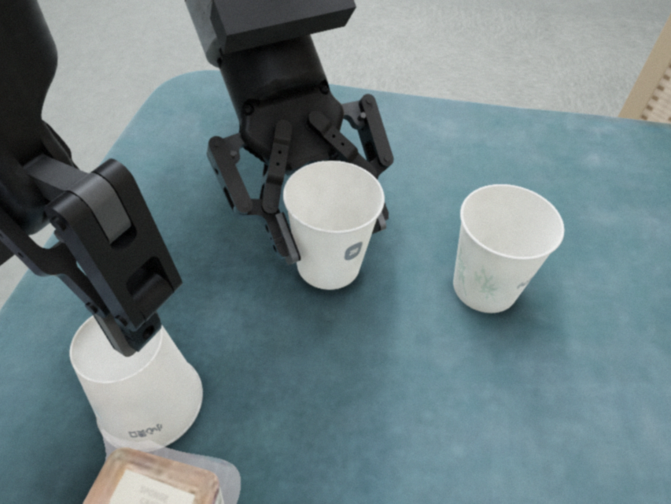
The distance between the lens and the point at (570, 119) is 59.6 centimeters.
The point at (75, 224) has a depth from the camera of 15.3 centimeters.
The white paper cup located at (328, 221) sits 45.0 centimeters from the camera.
From the viewpoint of this photo, the point at (510, 460) is 35.8 centimeters away.
The distance between the lens and the point at (446, 303) is 43.6 centimeters.
In this image, the depth of the point at (396, 402) is roughly 38.2 centimeters.
In camera coordinates, the point at (373, 109) has a depth of 42.6 centimeters.
